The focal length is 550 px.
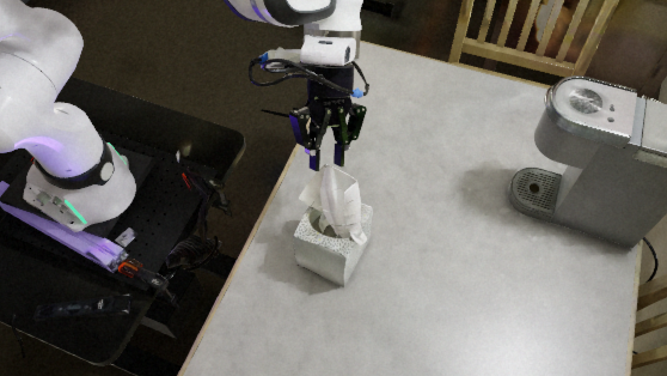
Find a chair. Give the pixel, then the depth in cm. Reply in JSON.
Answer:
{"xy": [464, 42], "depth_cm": 175.3}

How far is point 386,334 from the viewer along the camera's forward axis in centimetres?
102.1

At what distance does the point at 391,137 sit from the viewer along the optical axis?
1265mm

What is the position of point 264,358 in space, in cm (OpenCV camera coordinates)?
(-12.4, 30.8, 100.3)

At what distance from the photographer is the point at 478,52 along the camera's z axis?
69.32 inches

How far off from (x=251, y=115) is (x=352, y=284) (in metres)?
1.35

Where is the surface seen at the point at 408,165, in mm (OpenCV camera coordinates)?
(165, -49, 1221)

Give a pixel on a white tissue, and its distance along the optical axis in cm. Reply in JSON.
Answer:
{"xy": [322, 187], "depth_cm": 96.9}

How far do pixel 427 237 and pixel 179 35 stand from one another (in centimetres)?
185.3

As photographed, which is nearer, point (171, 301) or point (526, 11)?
point (171, 301)

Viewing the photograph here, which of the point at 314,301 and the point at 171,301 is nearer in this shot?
the point at 314,301

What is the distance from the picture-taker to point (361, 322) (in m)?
1.03

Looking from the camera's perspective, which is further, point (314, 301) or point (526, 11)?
point (526, 11)

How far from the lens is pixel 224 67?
2.43 metres

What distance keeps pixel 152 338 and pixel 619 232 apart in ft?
4.62

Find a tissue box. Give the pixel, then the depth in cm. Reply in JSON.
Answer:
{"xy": [318, 246], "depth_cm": 98.1}

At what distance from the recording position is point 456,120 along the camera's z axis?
1287 mm

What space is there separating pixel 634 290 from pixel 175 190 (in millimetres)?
948

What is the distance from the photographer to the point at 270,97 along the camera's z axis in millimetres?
2333

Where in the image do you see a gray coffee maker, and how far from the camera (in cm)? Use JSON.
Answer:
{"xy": [606, 164], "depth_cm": 94.1}

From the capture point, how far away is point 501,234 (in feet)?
3.70
